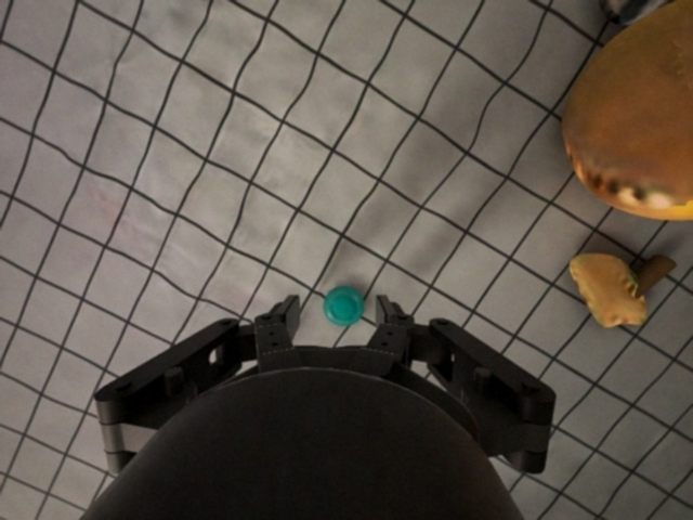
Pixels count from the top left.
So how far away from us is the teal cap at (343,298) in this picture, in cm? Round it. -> 18 cm
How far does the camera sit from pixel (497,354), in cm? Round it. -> 9 cm
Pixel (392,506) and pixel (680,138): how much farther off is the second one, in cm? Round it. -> 9 cm
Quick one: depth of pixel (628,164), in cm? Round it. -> 13 cm
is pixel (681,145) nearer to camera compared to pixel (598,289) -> Yes
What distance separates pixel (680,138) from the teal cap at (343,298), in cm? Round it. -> 18 cm
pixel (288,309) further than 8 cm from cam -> Yes
